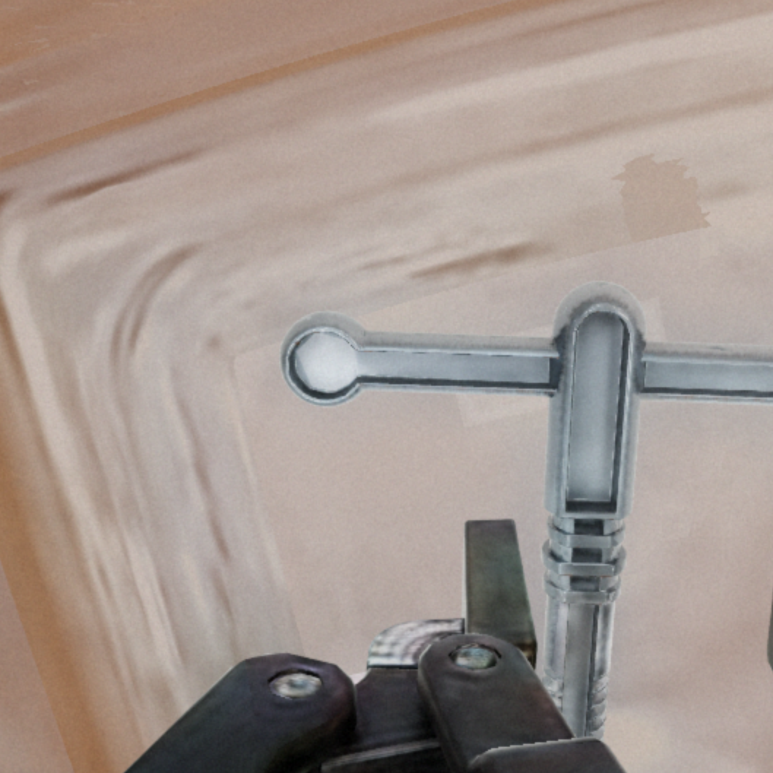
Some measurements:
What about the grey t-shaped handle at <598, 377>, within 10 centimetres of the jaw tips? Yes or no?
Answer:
Yes.
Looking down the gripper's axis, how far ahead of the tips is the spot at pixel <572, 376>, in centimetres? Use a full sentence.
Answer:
The fingertips would come level with the spot at pixel <572, 376> after a forward move of 4.5 centimetres.
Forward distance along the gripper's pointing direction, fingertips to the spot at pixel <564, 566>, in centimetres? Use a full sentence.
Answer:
Only counting the approach direction, the spot at pixel <564, 566> is forward of the fingertip plane by 4.6 centimetres.
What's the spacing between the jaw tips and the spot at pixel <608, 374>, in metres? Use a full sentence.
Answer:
The spot at pixel <608, 374> sits 0.054 metres from the gripper's fingertips.
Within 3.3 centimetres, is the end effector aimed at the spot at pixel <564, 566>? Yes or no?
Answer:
Yes.
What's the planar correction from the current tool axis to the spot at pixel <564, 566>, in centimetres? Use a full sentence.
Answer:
The in-plane displacement from the gripper axis to the spot at pixel <564, 566> amounts to 0.5 centimetres to the left and 1.8 centimetres down.
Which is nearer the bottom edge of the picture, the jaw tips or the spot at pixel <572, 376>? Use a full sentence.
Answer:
The jaw tips are closer to the bottom edge than the spot at pixel <572, 376>.
